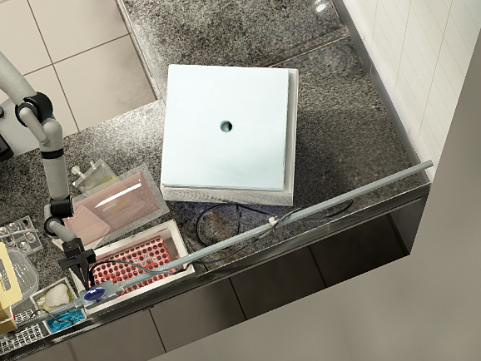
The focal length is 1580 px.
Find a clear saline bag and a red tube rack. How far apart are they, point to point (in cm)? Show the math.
Clear saline bag: pixel (95, 176), depth ~ 478.6 cm
Red tube rack: pixel (157, 249), depth ~ 459.2 cm
Offset across the image ~ 29.0 cm
Depth offset = 478.6 - 459.2 = 19.4 cm
Total distance = sqrt(offset across the image**2 + depth offset**2) = sqrt(29.0**2 + 19.4**2) = 34.9 cm
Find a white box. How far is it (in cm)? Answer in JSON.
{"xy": [43, 291], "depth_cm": 465.9}
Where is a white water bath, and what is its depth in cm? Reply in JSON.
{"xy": [170, 230], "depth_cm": 460.1}
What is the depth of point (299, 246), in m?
4.714
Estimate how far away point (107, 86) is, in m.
5.776
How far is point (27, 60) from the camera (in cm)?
581.6
